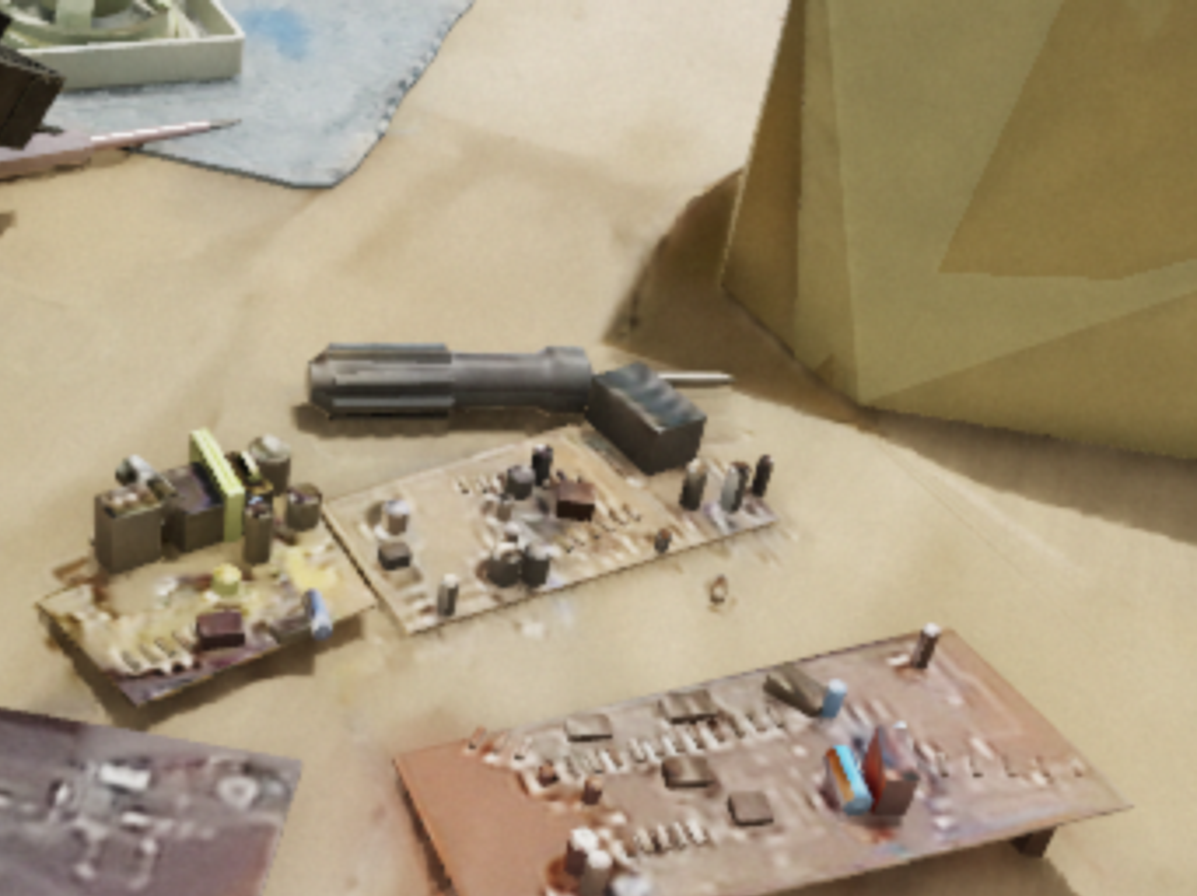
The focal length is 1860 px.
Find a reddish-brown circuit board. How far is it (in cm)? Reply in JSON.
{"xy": [593, 852], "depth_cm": 40.0}
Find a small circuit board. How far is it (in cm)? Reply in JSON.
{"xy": [250, 600], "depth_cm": 46.8}
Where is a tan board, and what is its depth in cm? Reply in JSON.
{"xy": [432, 526], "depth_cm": 50.5}
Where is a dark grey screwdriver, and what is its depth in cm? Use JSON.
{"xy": [561, 369], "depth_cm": 54.6}
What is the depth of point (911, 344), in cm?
57.6
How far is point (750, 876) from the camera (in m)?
0.410
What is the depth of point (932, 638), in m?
0.461
